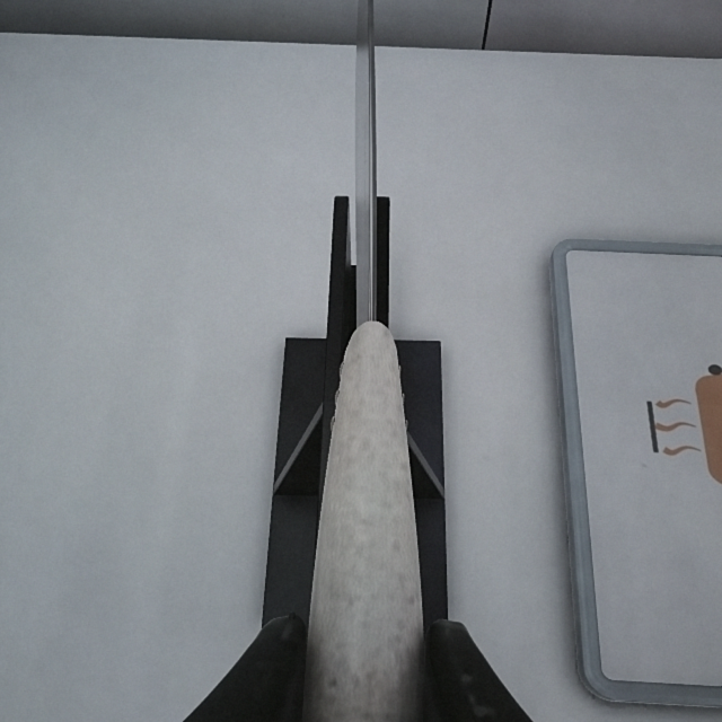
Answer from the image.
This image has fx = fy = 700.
How far off is the knife at (387, 668) from whoever took this picture (inches)? Answer in JSON.
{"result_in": 3.9}

Which lies at a shorter distance from the camera: the surface at (466, 443) or the surface at (566, 65)? Answer in JSON.
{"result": "surface at (466, 443)"}

Straight-line distance, the knife at (387, 668) to the surface at (566, 65) (inches)? Answer in JSON.
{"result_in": 17.3}

Compare the depth of the surface at (38, 245) and the surface at (203, 684); which is closer to the camera? Answer in JSON.
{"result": "surface at (203, 684)"}

How far does the surface at (593, 357) lie from the point of view of this shot (inches)? Answer in JSON.
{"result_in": 13.7}

Q: distance between the surface at (466, 443) and the surface at (441, 441) (inches)? Answer in JSON.
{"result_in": 0.6}

